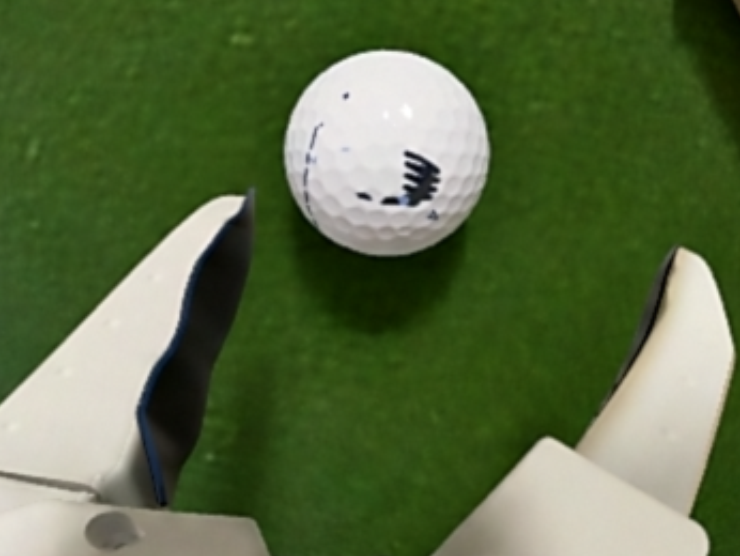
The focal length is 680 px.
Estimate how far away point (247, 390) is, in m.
0.175
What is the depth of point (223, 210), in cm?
10.5
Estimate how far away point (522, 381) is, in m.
0.169
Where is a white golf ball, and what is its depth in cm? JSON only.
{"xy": [366, 144], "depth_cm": 12.3}
